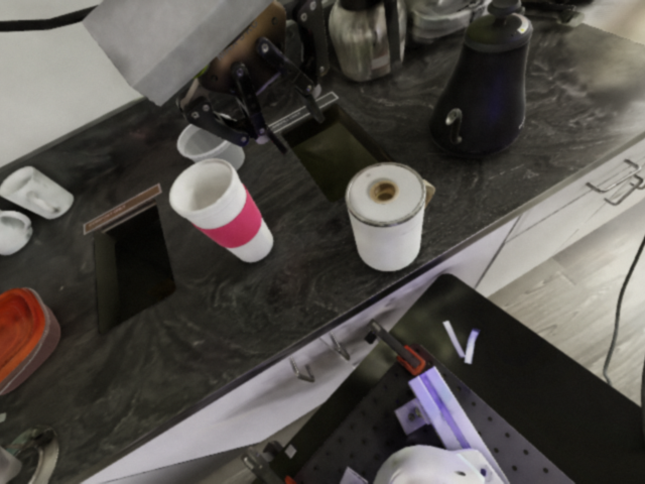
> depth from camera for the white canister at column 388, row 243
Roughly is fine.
Roughly 35 centimetres.
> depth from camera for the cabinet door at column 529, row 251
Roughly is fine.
Roughly 80 centimetres.
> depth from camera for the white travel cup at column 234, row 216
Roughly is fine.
Roughly 38 centimetres.
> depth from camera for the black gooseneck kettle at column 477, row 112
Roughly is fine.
Roughly 43 centimetres.
